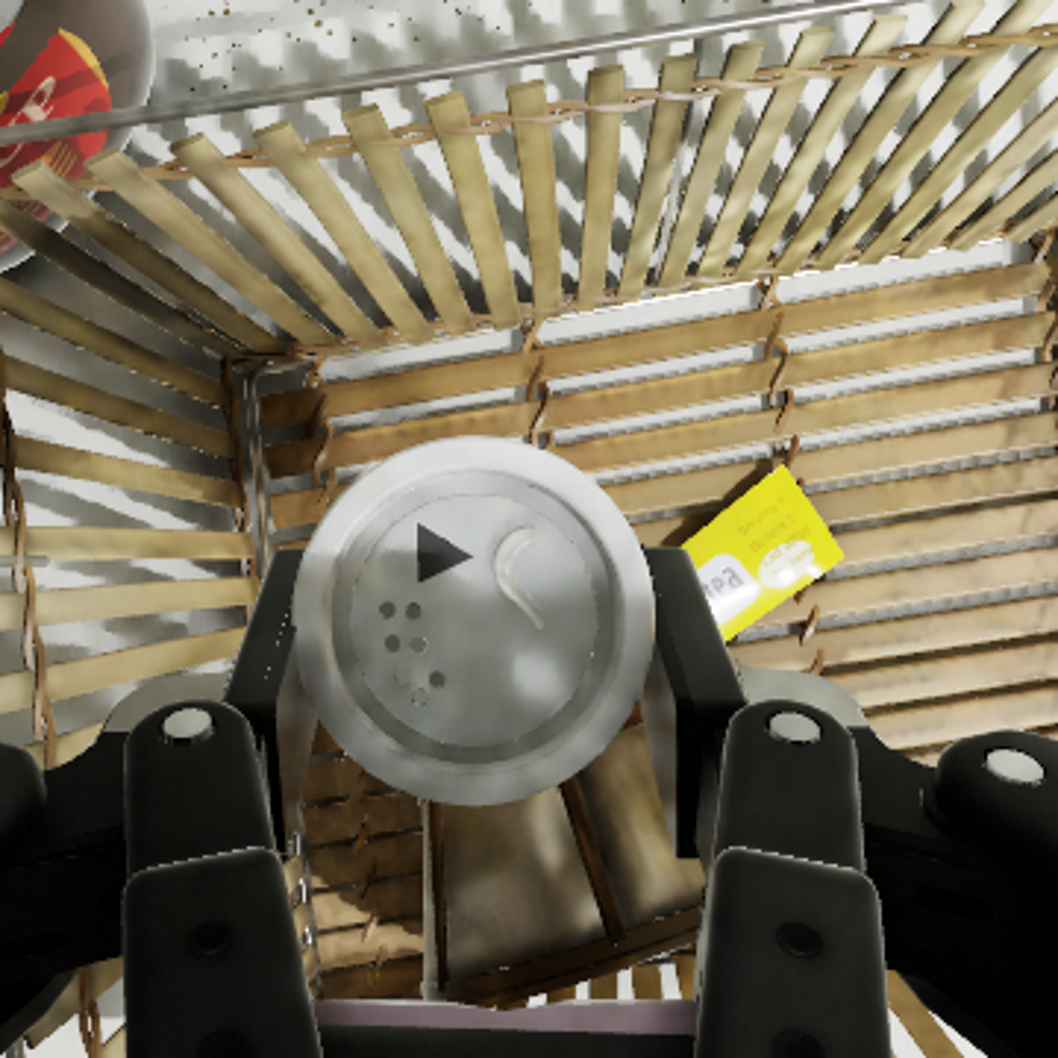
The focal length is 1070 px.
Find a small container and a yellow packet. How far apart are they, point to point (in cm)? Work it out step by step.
Small container: pixel (512, 662), depth ≈ 12.2 cm
Yellow packet: pixel (739, 586), depth ≈ 29.3 cm
Offset in the image plane ≈ 7.1 cm
Depth offset = 29.3 − 12.2 = 17.1 cm
Distance = √(offset in the image plane² + depth offset²) = √(7.1² + 17.1²) = 18.5 cm
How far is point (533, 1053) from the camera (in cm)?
7.2
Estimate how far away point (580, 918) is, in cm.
22.1
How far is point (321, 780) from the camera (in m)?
0.30
